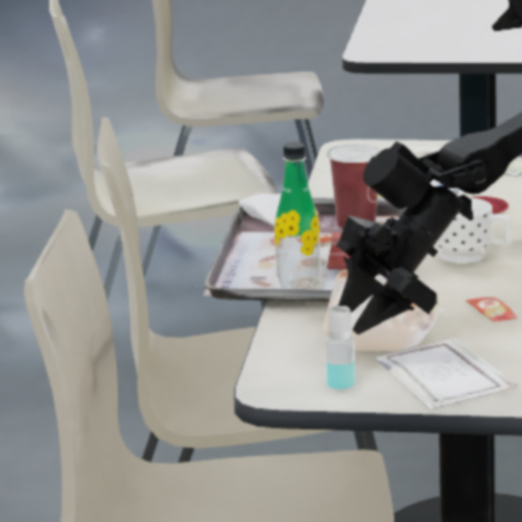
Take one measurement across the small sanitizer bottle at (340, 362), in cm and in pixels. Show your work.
Physical span: about 7.4 cm
Opposite edges: (340, 332), (340, 388)
Apparent span = 388 - 332 = 56 px
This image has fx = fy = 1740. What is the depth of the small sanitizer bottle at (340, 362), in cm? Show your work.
Distance = focal length * physical span / apparent span = 1740 * 7.4 / 56 = 229.9 cm
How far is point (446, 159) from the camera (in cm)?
220.8
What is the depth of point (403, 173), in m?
2.148
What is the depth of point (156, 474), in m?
2.684
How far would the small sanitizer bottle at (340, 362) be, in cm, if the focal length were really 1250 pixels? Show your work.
Distance = focal length * physical span / apparent span = 1250 * 7.4 / 56 = 165.2 cm
